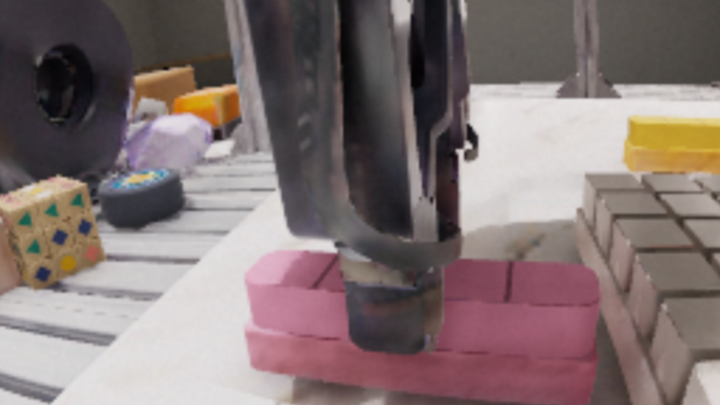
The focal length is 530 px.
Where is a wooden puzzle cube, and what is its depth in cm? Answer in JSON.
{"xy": [49, 237], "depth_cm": 30.4}
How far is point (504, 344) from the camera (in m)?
0.16
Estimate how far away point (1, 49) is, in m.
0.40
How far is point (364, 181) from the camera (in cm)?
9.8
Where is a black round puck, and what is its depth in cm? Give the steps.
Location: (158, 203)
Edge pixels: (101, 205), (182, 189)
Span in the image = sqrt((182 - 101)^2 + (205 - 189)^2) = 83 px
True span ≈ 6.4 cm
Distance from the camera = focal length * true span / span in the image = 530 * 6.4 / 83 = 40.9 cm
